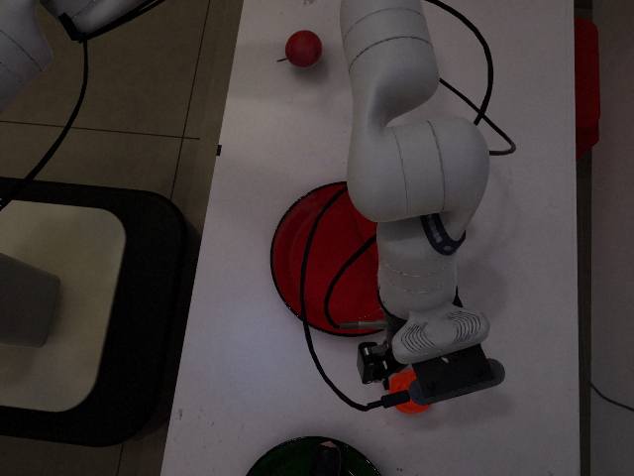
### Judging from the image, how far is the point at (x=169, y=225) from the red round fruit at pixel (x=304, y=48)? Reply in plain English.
In the real scene, the point at (x=169, y=225) and the red round fruit at pixel (x=304, y=48) are separated by 52.3 centimetres, point to point.

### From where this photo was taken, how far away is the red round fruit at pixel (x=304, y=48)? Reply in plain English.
The range from the camera to the red round fruit at pixel (x=304, y=48) is 90.1 centimetres.

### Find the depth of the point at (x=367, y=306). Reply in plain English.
The point at (x=367, y=306) appears at a camera distance of 83.4 centimetres.

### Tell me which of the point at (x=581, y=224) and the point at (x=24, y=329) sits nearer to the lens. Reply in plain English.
Of the point at (x=581, y=224) and the point at (x=24, y=329), nearest the camera position is the point at (x=24, y=329).

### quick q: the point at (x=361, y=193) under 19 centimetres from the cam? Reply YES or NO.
NO

